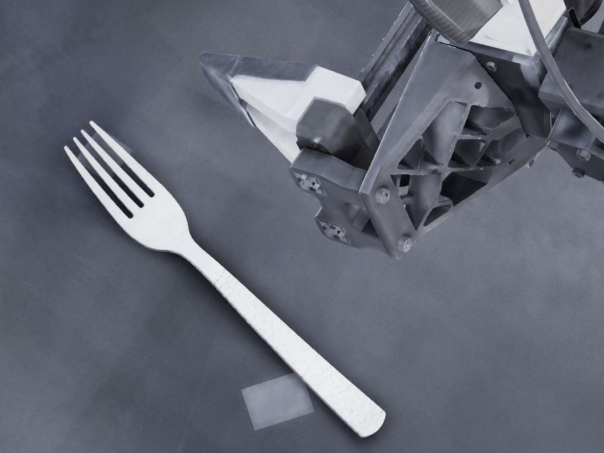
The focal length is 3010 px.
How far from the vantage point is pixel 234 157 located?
135.2 centimetres

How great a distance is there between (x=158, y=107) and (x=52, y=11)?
0.216ft

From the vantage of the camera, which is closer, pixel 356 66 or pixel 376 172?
pixel 376 172

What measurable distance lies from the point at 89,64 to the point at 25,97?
3.3 cm

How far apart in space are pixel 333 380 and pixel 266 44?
158mm

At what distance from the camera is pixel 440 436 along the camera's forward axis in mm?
1326

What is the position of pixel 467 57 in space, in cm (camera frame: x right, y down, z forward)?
(5.8, -6.0, 106.3)

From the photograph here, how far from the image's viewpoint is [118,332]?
4.366 ft

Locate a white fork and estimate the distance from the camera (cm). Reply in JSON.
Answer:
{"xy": [155, 227], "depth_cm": 134.0}

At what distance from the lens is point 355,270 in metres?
1.342

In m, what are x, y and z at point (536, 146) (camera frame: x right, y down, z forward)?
(0.086, -0.029, 1.108)

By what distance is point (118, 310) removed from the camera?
133.3 centimetres

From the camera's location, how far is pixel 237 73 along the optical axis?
1119 millimetres

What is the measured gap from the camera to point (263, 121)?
1.126 m

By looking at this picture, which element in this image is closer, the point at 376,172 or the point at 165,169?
the point at 376,172

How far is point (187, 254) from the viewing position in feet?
4.371

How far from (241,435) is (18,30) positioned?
211mm
